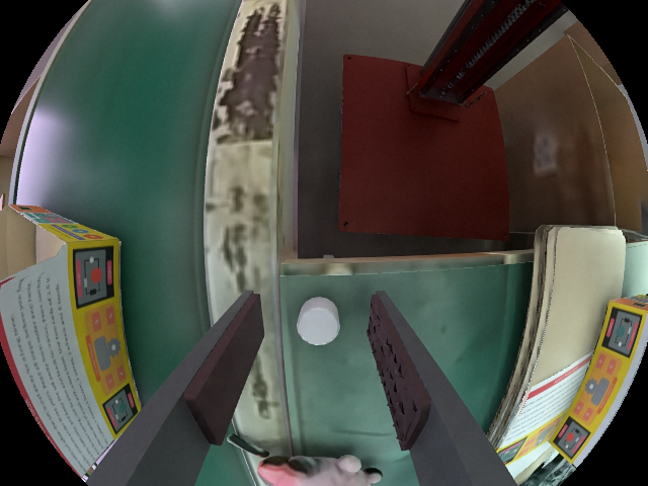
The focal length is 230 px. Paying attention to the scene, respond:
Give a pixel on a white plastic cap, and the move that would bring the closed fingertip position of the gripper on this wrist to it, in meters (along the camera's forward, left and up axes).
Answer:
(317, 321), offset (-0.002, -0.001, -0.001)

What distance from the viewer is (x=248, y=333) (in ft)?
0.23

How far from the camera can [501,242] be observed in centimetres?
85.0

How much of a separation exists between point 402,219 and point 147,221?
22.47 inches

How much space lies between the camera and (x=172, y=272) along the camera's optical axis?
11.2 cm

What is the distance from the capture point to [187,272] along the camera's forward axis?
0.11 m

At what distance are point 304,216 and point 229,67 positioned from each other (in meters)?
0.74

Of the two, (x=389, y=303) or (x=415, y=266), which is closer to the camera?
(x=389, y=303)

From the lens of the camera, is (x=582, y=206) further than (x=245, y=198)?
Yes

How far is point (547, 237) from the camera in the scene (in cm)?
8.5

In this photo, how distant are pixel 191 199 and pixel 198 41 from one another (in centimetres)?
12.2

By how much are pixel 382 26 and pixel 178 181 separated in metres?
1.31

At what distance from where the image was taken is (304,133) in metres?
0.82

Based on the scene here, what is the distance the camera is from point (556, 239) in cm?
8.1

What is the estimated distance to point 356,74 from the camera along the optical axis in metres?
0.56

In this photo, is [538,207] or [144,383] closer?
[144,383]

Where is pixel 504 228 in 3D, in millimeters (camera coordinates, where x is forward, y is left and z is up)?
(590, -578, 47)

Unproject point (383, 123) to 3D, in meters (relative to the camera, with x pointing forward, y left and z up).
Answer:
(0.574, -0.164, 0.332)
